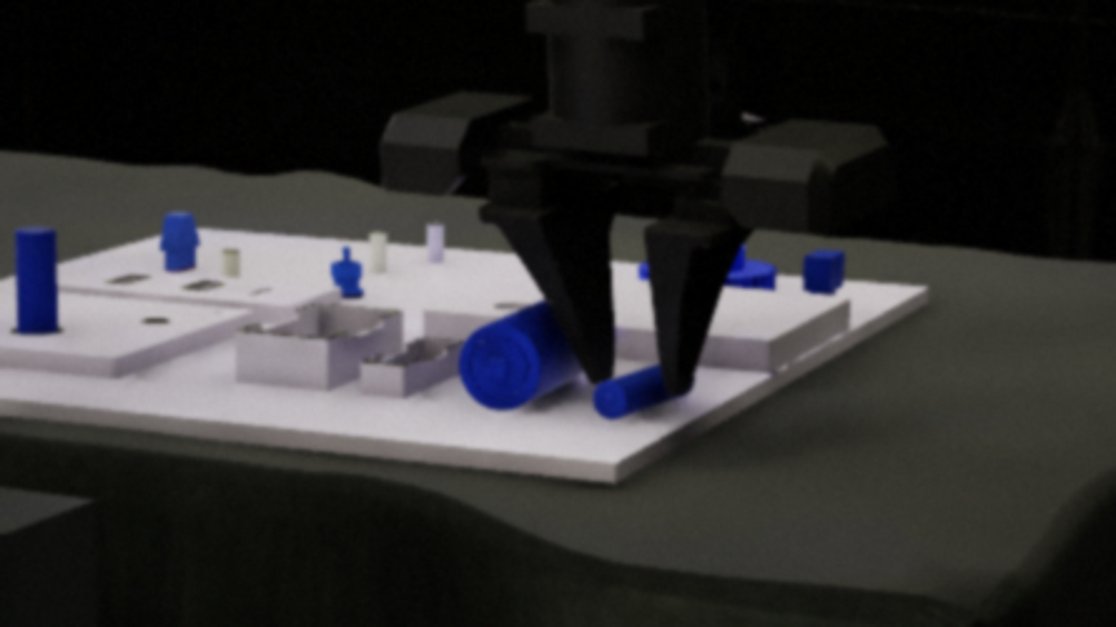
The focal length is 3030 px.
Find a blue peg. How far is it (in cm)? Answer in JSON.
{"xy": [33, 264], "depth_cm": 119.1}
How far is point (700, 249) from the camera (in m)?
1.089
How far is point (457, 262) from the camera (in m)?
1.432
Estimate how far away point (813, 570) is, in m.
0.934
